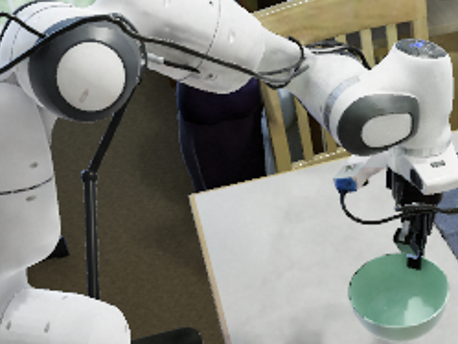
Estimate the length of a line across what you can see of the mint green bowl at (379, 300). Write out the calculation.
Physical size ~ 15.5 cm
Opposite edges: (347, 287), (446, 307)
Apparent size = sqrt((446 - 347)**2 + (307 - 287)**2) = 101 px
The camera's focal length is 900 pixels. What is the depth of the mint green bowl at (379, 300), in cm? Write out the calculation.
Distance = focal length * physical size / apparent size = 900 * 15.5 / 101 = 138.1 cm
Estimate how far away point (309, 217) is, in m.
1.734
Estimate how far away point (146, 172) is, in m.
3.081
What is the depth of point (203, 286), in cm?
268.7
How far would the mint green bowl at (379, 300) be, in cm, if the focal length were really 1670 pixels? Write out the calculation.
Distance = focal length * physical size / apparent size = 1670 * 15.5 / 101 = 256.3 cm
